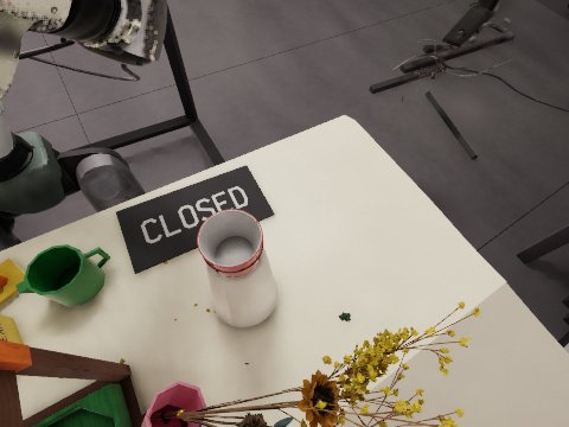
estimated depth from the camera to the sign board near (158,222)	455mm
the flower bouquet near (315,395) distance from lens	203mm
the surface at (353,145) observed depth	548mm
